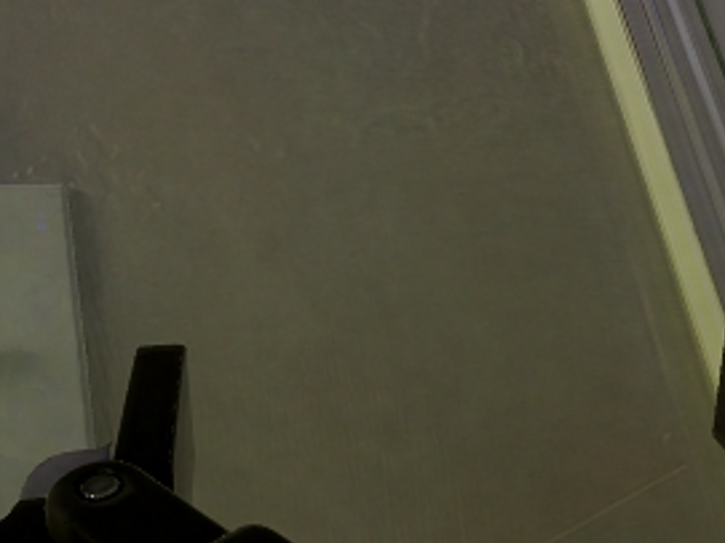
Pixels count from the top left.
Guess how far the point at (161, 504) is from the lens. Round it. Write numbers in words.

ten centimetres

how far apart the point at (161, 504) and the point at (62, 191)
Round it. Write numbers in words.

twenty-three centimetres

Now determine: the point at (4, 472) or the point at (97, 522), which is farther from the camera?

the point at (4, 472)

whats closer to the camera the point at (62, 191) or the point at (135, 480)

the point at (135, 480)

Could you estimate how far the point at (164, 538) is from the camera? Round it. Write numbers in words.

ten centimetres

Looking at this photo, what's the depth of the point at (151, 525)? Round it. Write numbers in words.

ten centimetres

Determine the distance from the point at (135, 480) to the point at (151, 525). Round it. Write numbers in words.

one centimetre

